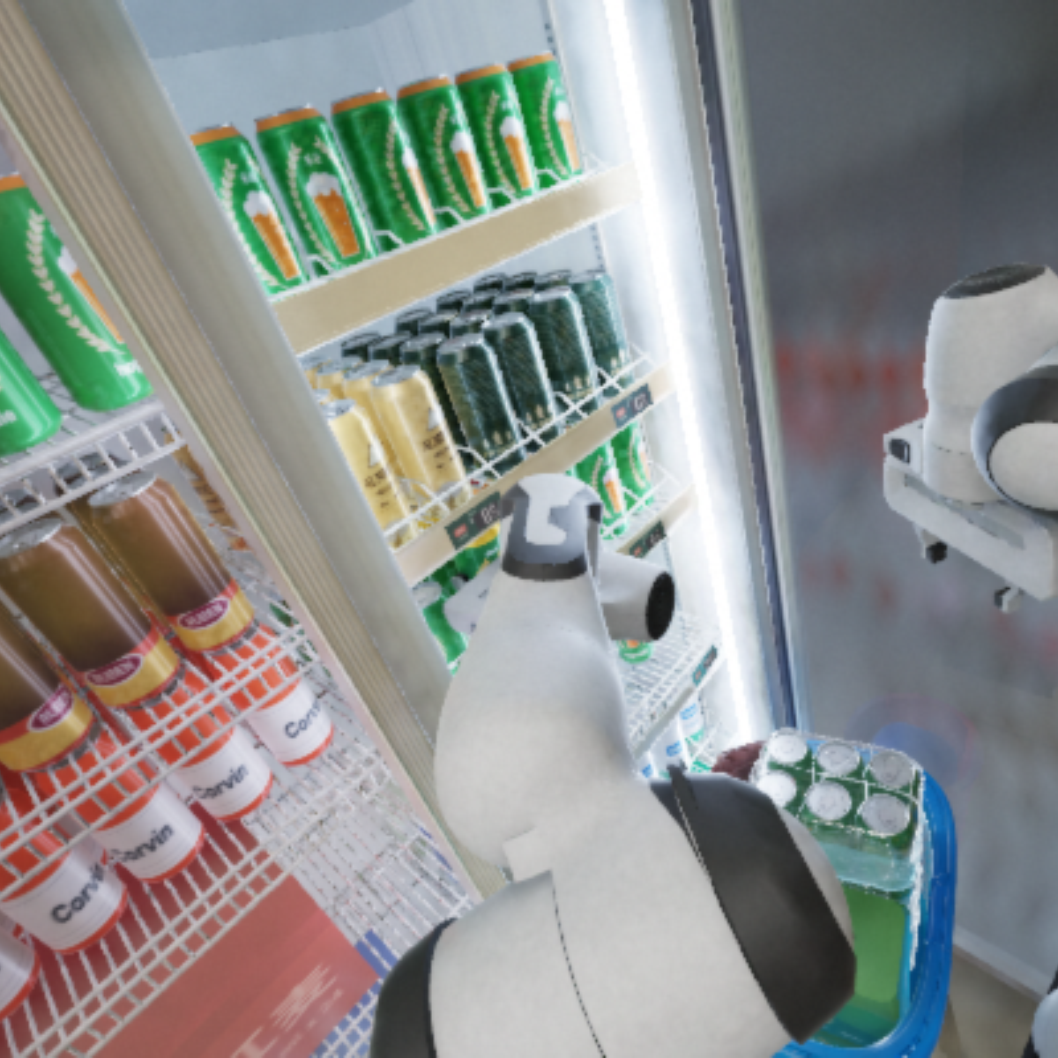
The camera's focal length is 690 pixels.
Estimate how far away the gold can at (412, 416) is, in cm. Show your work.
Actual size: about 14.5 cm
Opposite edges: (391, 369), (445, 491)
Size in pixels = sqrt((445 - 391)^2 + (491 - 369)^2) = 133 px
Distance from the camera = focal length * actual size / size in pixels = 690 * 14.5 / 133 = 75.2 cm
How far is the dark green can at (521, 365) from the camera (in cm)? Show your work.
Actual size: about 14.2 cm
Opposite edges: (502, 314), (544, 425)
Size in pixels = sqrt((544 - 502)^2 + (425 - 314)^2) = 119 px
Distance from the camera = focal length * actual size / size in pixels = 690 * 14.2 / 119 = 82.3 cm
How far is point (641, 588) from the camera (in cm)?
67.3
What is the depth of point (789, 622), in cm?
111.9
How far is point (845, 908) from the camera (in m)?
0.288
